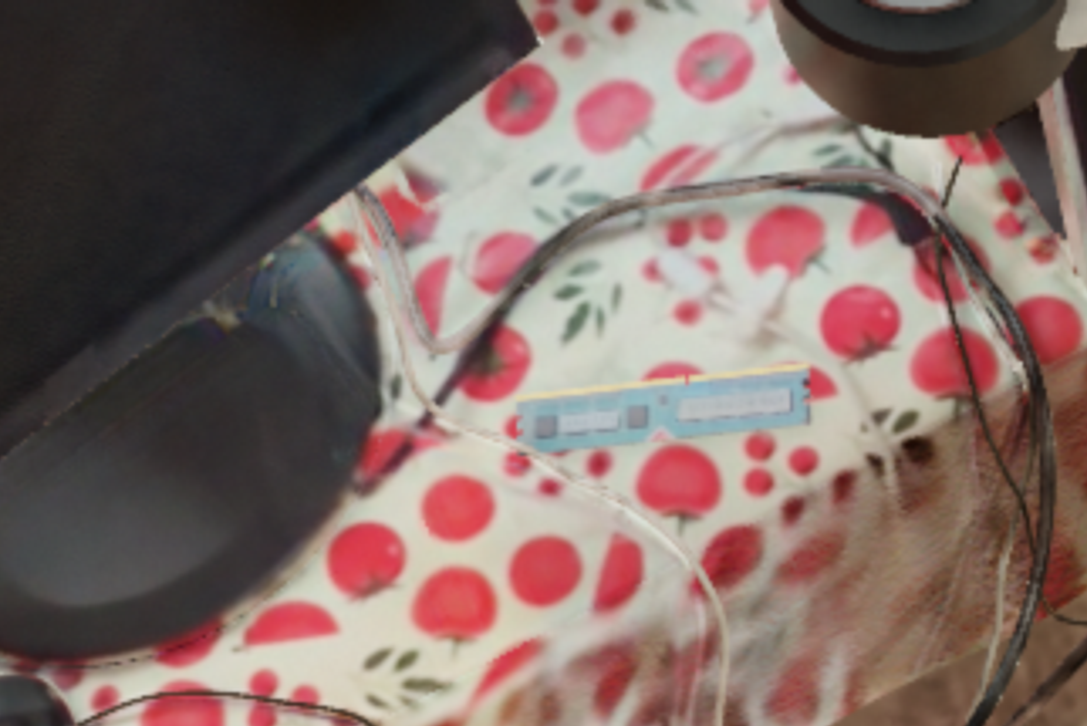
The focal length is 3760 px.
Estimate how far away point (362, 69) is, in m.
1.48
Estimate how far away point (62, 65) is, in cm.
138.7
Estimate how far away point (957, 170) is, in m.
1.68
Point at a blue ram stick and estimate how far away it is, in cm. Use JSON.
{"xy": [778, 400], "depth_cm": 166.1}
